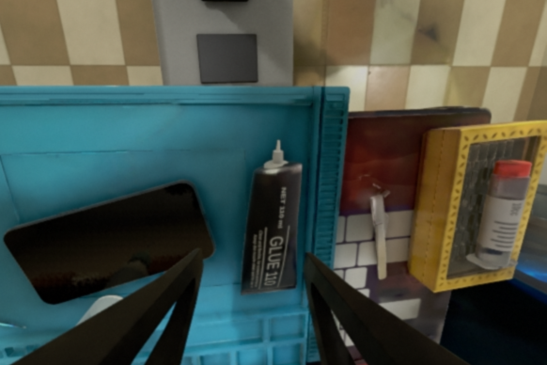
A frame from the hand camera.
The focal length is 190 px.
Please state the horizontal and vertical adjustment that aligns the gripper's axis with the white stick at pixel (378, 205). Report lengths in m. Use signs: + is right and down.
(+0.122, +0.013)

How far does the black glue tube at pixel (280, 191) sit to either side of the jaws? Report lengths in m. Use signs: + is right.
+0.019

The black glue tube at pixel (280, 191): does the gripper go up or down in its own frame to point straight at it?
up

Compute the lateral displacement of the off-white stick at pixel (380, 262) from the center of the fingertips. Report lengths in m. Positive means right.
+0.136

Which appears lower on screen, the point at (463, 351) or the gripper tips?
The point at (463, 351).

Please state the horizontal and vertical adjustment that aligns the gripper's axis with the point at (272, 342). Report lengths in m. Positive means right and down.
(+0.022, +0.159)

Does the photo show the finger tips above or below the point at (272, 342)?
Above.

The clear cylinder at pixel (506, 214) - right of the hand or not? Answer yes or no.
Yes.

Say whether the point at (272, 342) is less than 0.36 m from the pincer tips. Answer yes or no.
Yes.

